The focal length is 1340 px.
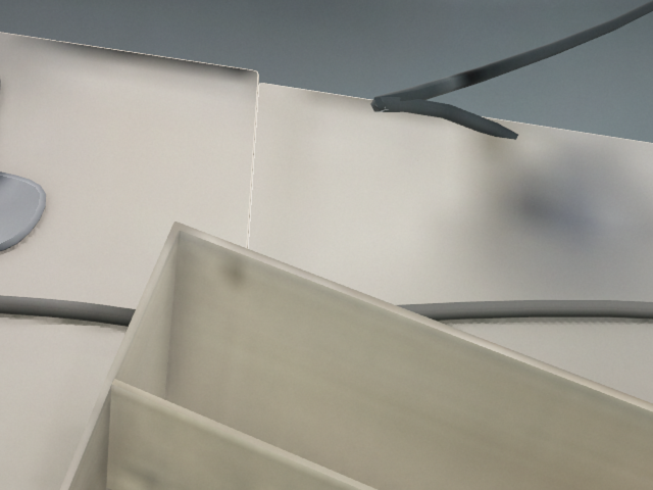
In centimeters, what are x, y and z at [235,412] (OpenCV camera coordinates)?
(-3.7, 6.9, 55.1)

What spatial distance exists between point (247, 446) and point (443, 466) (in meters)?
0.099

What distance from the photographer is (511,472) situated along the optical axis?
1.686 feet

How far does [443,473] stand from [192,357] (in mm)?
109

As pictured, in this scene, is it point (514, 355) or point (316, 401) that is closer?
point (514, 355)

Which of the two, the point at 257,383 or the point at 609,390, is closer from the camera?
the point at 609,390

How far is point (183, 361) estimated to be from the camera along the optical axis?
53.8 cm

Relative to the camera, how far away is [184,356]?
536 millimetres

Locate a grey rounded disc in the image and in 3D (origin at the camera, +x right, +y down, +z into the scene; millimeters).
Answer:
(2, 204), at (-151, -19, 626)

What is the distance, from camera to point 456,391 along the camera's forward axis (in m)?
0.491

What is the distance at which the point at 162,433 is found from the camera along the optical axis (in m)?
0.476

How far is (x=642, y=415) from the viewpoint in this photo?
465mm

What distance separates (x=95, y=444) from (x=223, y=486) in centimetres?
4.9

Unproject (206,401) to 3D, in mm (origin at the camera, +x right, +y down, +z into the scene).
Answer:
(-49, 64, 552)

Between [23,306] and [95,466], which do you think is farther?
[23,306]

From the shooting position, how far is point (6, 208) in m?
0.624

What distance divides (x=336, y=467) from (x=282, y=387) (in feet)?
0.160

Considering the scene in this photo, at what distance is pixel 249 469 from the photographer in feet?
1.545
